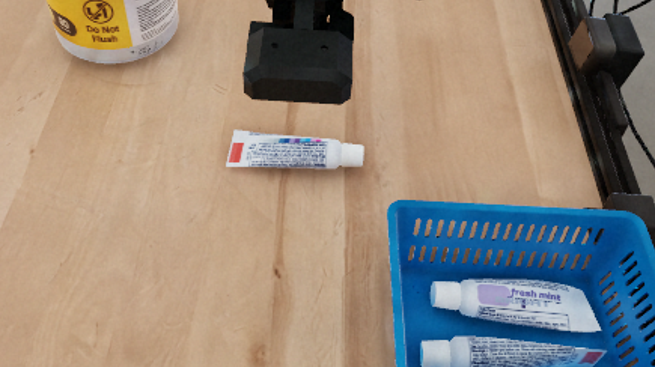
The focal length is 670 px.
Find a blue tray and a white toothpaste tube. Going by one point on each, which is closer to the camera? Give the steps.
Blue tray: pixel (414, 330), depth ≈ 41.2 cm
White toothpaste tube: pixel (255, 145), depth ≈ 50.2 cm
Comparison: 41.2 < 50.2
Closer to the camera: blue tray
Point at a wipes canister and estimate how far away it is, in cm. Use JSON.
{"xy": [130, 12], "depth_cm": 53.5}
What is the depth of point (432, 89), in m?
0.560
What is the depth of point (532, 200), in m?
0.484
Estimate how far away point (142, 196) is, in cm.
47.9
